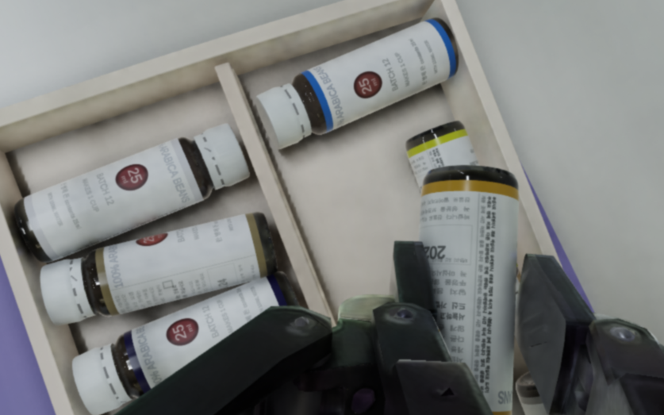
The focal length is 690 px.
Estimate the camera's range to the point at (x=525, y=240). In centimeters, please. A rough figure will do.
~26 centimeters

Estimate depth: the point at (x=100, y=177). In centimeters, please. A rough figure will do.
~23 centimeters

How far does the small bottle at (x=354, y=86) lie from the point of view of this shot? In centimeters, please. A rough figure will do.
~25 centimeters

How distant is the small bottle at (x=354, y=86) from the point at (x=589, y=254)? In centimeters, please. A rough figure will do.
~12 centimeters

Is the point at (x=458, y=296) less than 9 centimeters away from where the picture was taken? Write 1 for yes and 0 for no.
0

